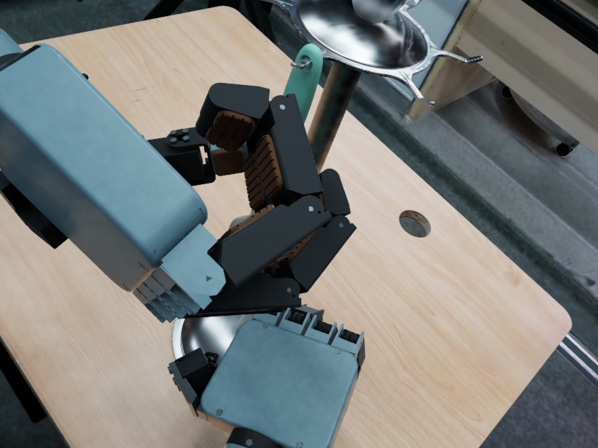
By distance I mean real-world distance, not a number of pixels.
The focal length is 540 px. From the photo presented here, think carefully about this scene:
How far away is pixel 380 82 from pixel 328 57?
71.62 inches

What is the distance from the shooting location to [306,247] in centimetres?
27.4

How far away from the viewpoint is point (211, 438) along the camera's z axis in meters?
0.515

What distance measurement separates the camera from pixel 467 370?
2.108ft

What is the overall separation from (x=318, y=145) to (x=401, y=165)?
51.5 cm

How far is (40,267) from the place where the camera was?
0.573m

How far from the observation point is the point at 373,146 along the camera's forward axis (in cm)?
85.6

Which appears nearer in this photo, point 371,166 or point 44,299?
point 44,299

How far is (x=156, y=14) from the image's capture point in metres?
1.782

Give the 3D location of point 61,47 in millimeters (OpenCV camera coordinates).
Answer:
(-350, -261, 794)

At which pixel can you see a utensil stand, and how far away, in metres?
(384, 48), 0.279 metres

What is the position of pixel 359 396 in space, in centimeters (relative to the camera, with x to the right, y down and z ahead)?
(6.6, 18.7, 58.3)

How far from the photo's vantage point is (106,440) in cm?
48.9

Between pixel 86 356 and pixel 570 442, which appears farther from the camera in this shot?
pixel 570 442

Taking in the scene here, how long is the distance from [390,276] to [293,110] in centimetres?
49.7

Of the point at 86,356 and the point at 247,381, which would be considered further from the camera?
the point at 86,356

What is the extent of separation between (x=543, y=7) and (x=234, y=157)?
3.741 ft

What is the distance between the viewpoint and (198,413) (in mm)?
426
